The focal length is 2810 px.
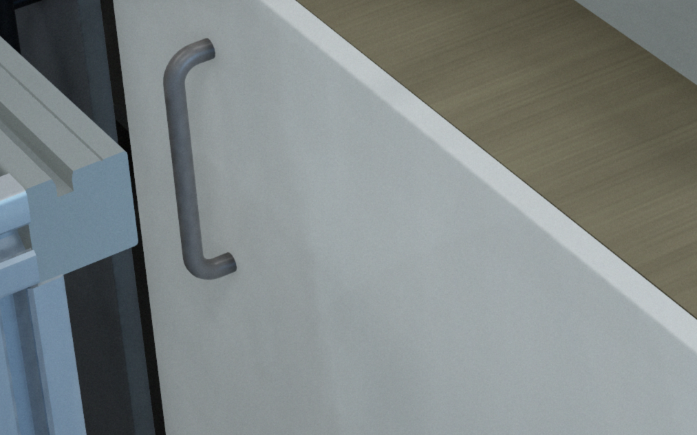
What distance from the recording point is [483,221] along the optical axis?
1.07 meters

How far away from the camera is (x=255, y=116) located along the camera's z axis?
1222 mm

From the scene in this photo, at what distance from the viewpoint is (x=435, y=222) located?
1104 millimetres

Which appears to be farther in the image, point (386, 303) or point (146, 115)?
point (146, 115)

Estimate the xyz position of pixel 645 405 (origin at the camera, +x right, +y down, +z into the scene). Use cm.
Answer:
(10.6, 6.7, 100.7)

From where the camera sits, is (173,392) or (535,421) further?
(173,392)

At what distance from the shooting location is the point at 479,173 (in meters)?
1.06

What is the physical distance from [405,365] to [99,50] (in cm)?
25.0

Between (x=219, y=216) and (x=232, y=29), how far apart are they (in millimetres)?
121

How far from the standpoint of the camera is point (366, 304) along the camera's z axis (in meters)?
1.19

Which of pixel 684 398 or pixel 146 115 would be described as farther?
pixel 146 115

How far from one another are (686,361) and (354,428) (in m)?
0.30

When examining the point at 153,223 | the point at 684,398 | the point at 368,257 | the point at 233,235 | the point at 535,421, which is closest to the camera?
the point at 684,398

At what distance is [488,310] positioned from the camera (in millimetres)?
1091

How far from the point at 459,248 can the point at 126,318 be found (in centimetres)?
36.0

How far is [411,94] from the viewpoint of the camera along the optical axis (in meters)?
1.11

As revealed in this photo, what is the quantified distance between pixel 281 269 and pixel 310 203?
0.06 m

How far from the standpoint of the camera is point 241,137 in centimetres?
124.3

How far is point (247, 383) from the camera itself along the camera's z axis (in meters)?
1.34

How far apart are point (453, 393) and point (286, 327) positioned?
151 millimetres

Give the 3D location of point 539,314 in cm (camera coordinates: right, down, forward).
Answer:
(7.1, 3.6, 105.4)

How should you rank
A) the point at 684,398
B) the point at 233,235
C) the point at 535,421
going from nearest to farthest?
1. the point at 684,398
2. the point at 535,421
3. the point at 233,235

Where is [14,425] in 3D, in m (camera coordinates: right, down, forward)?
(-0.118, 0.074, 0.995)
